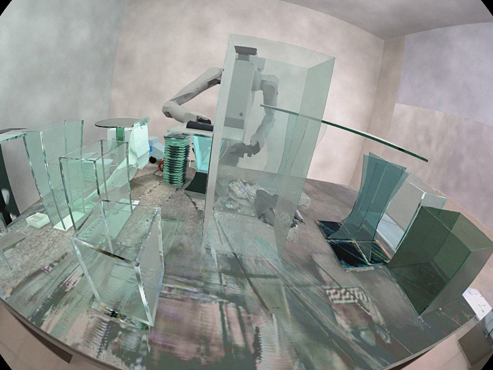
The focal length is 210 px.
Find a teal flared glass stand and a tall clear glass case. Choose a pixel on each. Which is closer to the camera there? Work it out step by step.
Teal flared glass stand: pixel (353, 233), depth ≈ 74.5 cm
Tall clear glass case: pixel (246, 216), depth ≈ 55.8 cm
Depths: 55.8 < 74.5
Closer: tall clear glass case
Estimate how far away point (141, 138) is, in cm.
72.3
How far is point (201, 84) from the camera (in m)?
1.36
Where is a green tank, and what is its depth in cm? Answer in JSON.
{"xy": [445, 251], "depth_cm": 37.6}
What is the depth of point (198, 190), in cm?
92.1
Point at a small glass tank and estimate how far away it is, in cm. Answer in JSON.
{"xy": [125, 261], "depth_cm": 25.5}
